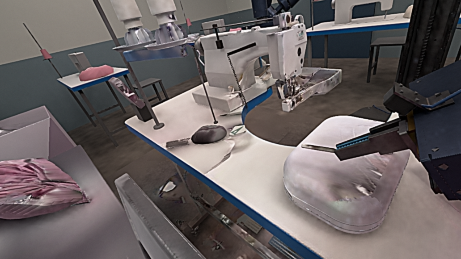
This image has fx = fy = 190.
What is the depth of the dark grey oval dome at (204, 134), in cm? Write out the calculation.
Actual span ≈ 11.0 cm
Edge pixels: (191, 137), (226, 130)
Span in pixels = √((226 - 191)² + (137 - 130)²) = 36 px
Distance = focal length × actual span / span in pixels = 190 × 11.0 / 36 = 58.1 cm
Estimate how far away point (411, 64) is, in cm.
88.3
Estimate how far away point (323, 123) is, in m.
0.418
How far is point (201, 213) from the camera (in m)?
1.171
